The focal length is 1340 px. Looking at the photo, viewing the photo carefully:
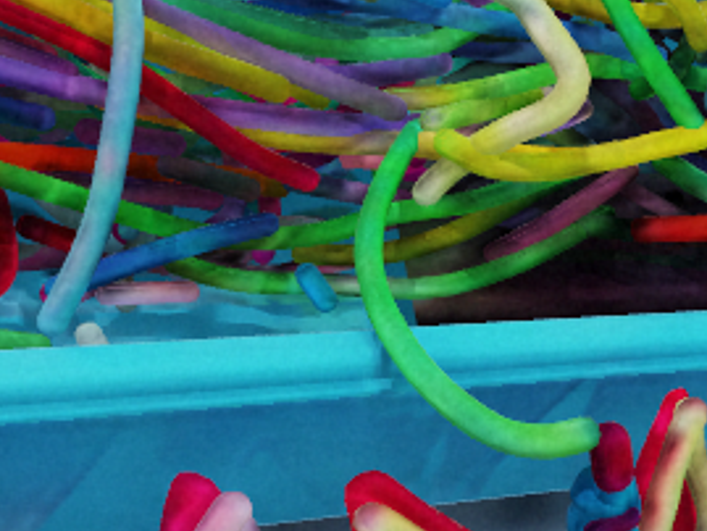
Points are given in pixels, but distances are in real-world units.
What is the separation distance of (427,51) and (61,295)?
125 millimetres

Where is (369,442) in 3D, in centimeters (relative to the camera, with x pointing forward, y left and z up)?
(31.2, -0.4, -4.1)

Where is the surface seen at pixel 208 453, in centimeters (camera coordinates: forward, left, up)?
(29.8, 3.2, -4.2)

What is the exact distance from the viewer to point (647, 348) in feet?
1.010

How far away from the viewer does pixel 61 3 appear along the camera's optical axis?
1.093 feet

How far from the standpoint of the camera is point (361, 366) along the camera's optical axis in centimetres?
28.4

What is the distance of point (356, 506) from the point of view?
10.03 inches

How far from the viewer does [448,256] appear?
39.1cm

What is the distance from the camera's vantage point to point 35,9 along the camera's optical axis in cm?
33.4

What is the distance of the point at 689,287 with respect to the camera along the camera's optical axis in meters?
0.394

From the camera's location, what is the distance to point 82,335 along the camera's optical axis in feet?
1.101

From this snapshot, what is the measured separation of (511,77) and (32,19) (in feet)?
0.400

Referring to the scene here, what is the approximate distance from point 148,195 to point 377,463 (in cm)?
10.4

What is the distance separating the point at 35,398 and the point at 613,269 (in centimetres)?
19.1
